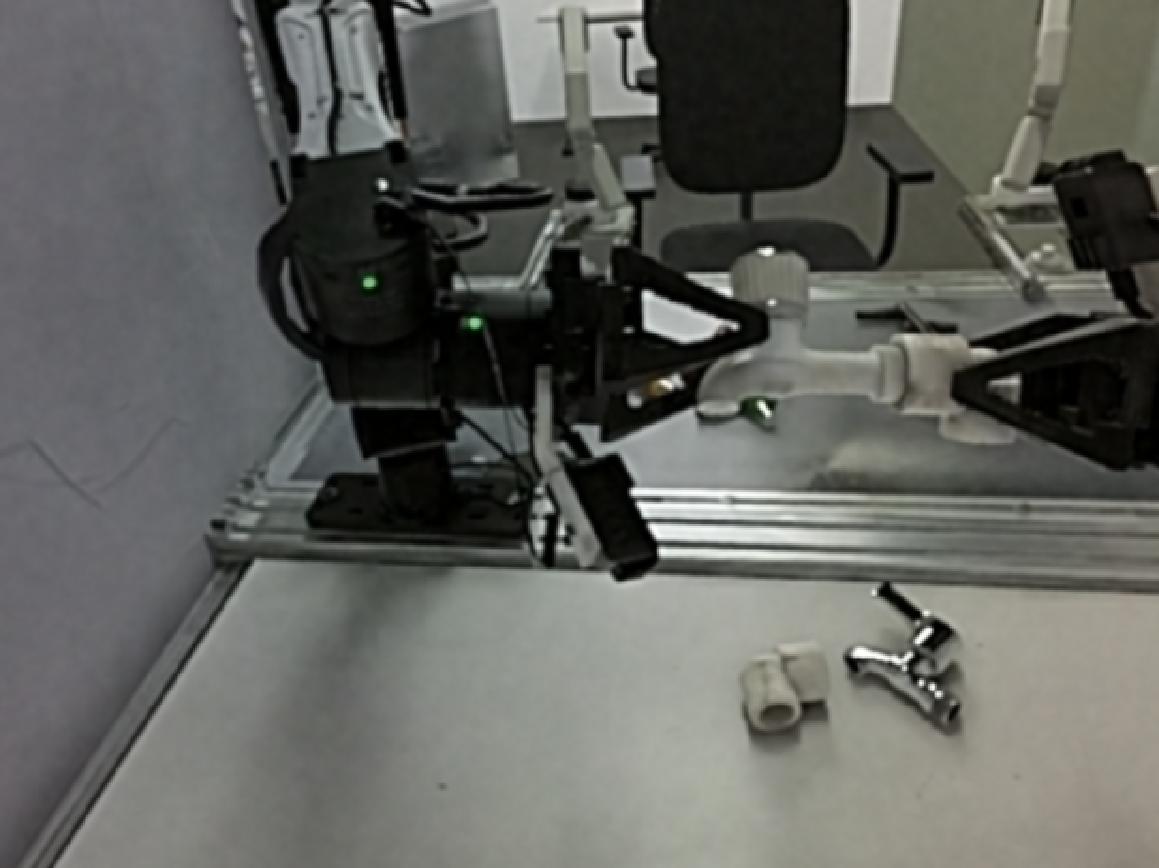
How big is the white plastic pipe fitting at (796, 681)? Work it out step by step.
Actual size ≈ 5.9 cm
Opposite edges: (744, 698), (828, 671)
Size in pixels = √((828 − 744)² + (698 − 671)²) = 88 px
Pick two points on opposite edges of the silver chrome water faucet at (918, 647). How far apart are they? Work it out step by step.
Actual size ≈ 5.8 cm
Opposite edges: (896, 687), (935, 618)
Size in pixels = √((935 − 896)² + (687 − 618)²) = 79 px
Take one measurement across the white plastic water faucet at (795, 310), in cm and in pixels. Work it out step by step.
Actual size ≈ 7.0 cm
Opposite edges: (791, 252), (802, 392)
Size in pixels = √((802 − 791)² + (392 − 252)²) = 140 px
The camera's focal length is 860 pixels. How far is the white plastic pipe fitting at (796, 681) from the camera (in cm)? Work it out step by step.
Depth = focal length × actual size ÷ size in pixels = 860 × 5.9 ÷ 88 = 57.7 cm
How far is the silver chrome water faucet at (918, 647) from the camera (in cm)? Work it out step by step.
Depth = focal length × actual size ÷ size in pixels = 860 × 5.8 ÷ 79 = 63.1 cm
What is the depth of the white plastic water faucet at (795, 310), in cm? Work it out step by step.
Depth = focal length × actual size ÷ size in pixels = 860 × 7.0 ÷ 140 = 43.0 cm
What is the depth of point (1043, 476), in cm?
76.8
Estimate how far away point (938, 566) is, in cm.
67.9
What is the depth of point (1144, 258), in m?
0.391
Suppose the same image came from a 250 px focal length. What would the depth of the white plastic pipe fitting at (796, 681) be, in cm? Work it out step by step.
Depth = focal length × actual size ÷ size in pixels = 250 × 5.9 ÷ 88 = 16.8 cm
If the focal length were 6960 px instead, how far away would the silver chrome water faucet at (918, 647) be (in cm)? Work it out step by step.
Depth = focal length × actual size ÷ size in pixels = 6960 × 5.8 ÷ 79 = 511.0 cm
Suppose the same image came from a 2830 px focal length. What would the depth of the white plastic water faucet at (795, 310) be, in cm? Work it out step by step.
Depth = focal length × actual size ÷ size in pixels = 2830 × 7.0 ÷ 140 = 141.5 cm
